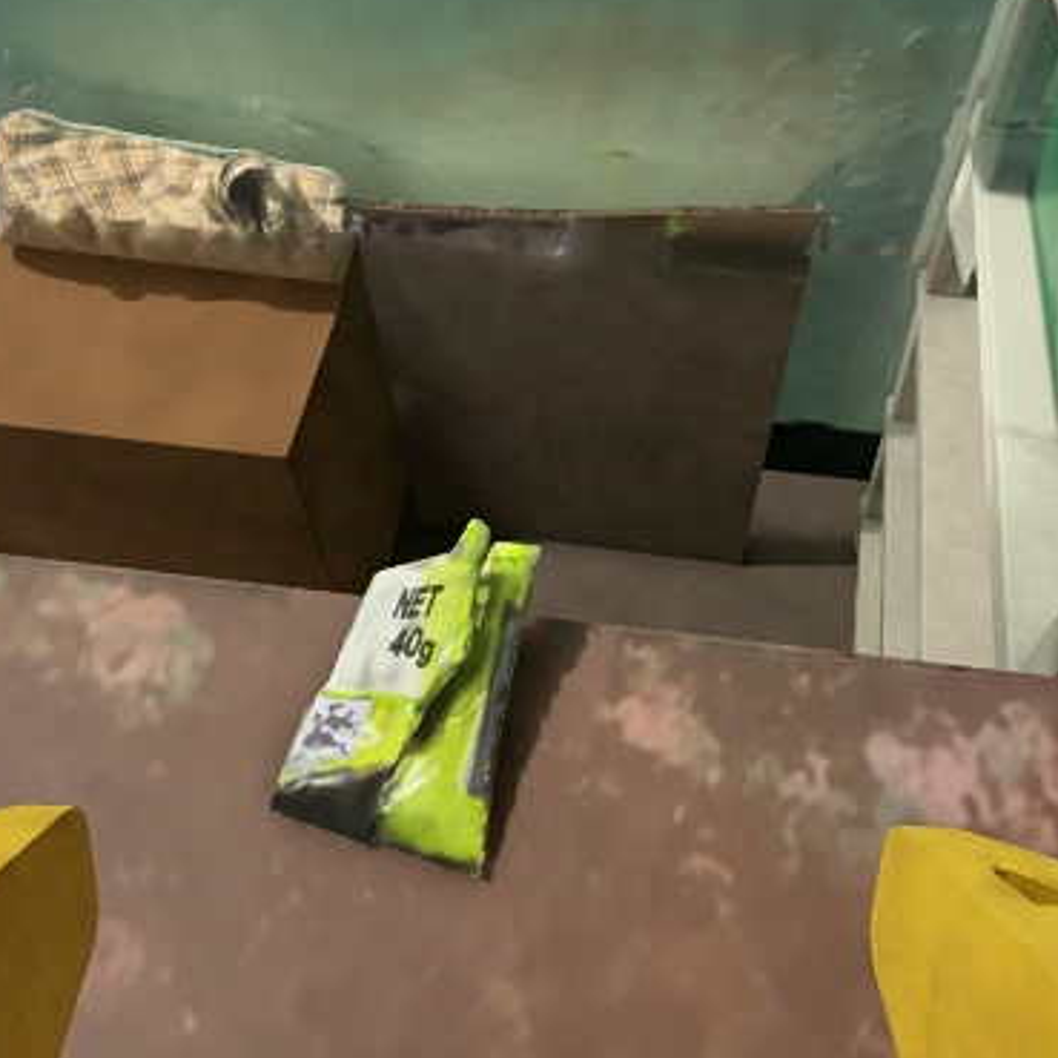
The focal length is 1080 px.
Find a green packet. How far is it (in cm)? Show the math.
Position in the image: (342, 787)
Opposite edges: (341, 648), (435, 696)
Span in the image = √((435 − 341)² + (696 − 648)²) = 106 px
True span ≈ 3.1 cm
Depth = focal length × true span / span in the image = 1080 × 3.1 / 106 = 31.6 cm
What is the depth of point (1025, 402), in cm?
53.1
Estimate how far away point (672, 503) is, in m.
1.023
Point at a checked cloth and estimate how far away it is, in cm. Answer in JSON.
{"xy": [302, 227], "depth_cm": 79.5}
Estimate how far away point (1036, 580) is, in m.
0.470
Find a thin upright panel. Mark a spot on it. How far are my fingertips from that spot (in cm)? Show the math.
Where the fingertips would meet: pixel (482, 869), depth ≈ 9.2 cm
Thin upright panel: pixel (511, 417), depth ≈ 96.4 cm
Ahead = object depth − fingertip depth = 96.4 − 9.2 = 87.2 cm
Right of the fingertips ≈ 3.8 cm
Down from the fingertips ≈ 0.0 cm
Distance = √(ahead² + right² + down²) = √(87.2² + 3.8² + 0.0²) = 87.3 cm
